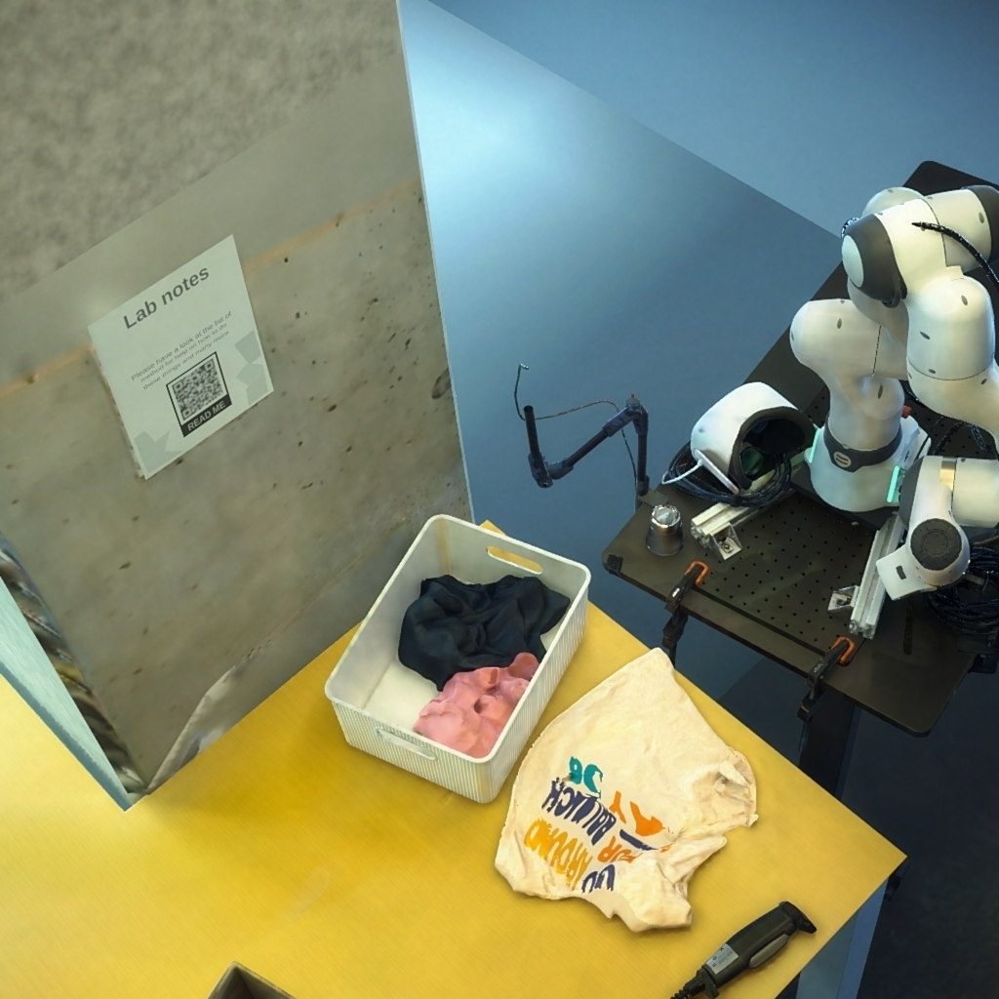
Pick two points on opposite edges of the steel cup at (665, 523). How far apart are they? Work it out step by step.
Actual size ≈ 8.8 cm
Edges: (665, 504), (665, 555)
Size in pixels = 555 - 504 = 51 px
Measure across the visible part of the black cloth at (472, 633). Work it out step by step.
Actual size ≈ 24.5 cm
Edges: (401, 633), (547, 633)
Size in pixels = 547 - 401 = 146 px
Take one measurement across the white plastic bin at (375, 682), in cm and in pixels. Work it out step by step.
Actual size ≈ 40.8 cm
Edges: (397, 765), (518, 541)
Size in pixels = √((518 - 397)² + (765 - 541)²) = 255 px
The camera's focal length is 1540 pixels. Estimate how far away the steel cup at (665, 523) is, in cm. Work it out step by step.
Depth = focal length × actual size / size in pixels = 1540 × 8.8 / 51 = 265.7 cm
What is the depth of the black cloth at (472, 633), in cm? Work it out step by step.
Depth = focal length × actual size / size in pixels = 1540 × 24.5 / 146 = 258.4 cm
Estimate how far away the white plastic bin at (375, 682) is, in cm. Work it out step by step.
Depth = focal length × actual size / size in pixels = 1540 × 40.8 / 255 = 246.4 cm
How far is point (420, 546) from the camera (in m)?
2.503
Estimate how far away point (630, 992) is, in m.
2.180
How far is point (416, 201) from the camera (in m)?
2.092
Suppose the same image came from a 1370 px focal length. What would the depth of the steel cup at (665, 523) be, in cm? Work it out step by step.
Depth = focal length × actual size / size in pixels = 1370 × 8.8 / 51 = 236.4 cm
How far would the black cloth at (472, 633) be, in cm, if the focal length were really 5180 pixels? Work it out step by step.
Depth = focal length × actual size / size in pixels = 5180 × 24.5 / 146 = 869.2 cm
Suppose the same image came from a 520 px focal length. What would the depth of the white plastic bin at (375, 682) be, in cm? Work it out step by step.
Depth = focal length × actual size / size in pixels = 520 × 40.8 / 255 = 83.2 cm
